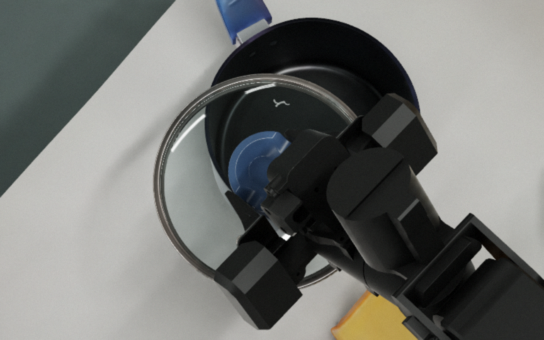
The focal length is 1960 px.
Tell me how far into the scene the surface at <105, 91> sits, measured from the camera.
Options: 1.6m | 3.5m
1.6m
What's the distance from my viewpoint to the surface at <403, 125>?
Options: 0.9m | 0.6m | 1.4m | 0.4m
1.4m
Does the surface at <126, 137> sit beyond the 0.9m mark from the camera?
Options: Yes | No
Yes
